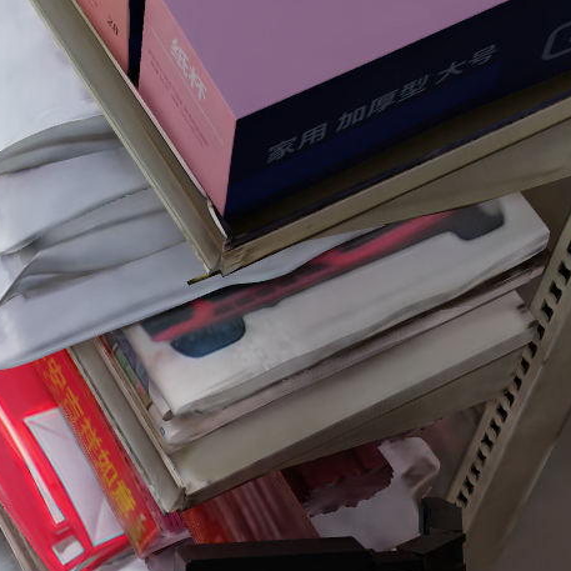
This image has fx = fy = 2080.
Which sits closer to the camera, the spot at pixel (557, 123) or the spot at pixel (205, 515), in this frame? The spot at pixel (557, 123), I think.
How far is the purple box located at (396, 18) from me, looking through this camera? About 1.036 metres from the camera.
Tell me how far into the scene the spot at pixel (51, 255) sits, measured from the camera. Roughly 1.235 metres.
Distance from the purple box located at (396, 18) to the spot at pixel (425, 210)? About 0.168 metres, straight-line.
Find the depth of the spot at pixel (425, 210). It's about 1.175 metres away.
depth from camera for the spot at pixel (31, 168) It's about 1.224 metres away.
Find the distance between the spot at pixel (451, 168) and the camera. 1.143 metres from the camera.
